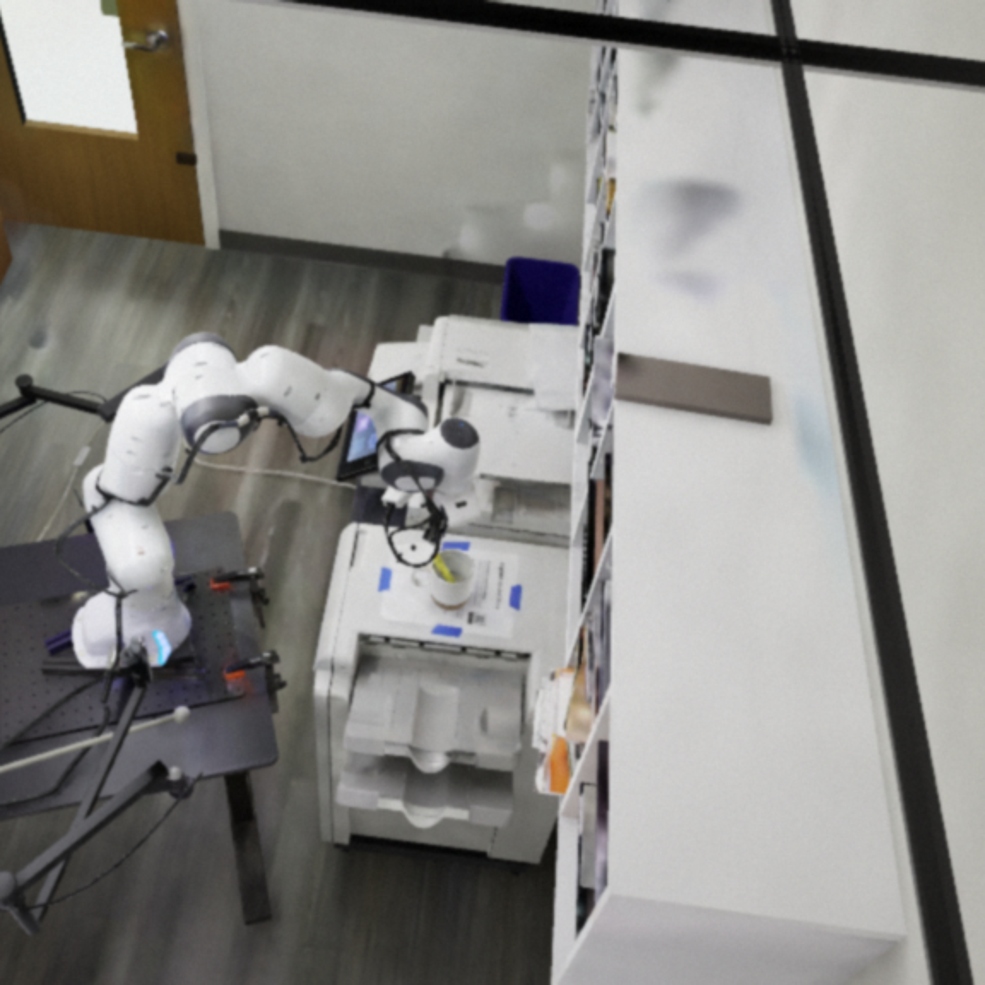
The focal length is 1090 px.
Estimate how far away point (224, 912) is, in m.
2.85
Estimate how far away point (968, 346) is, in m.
1.18
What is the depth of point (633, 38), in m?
0.42
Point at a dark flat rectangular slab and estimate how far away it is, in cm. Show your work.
Location: (698, 395)
Opposite edges: (615, 375), (770, 401)
Span in pixels = sqrt((770 - 615)**2 + (401 - 375)**2) = 157 px
Real span ~ 22.9 cm
Depth = focal length * real span / span in pixels = 1090 * 22.9 / 157 = 159.0 cm
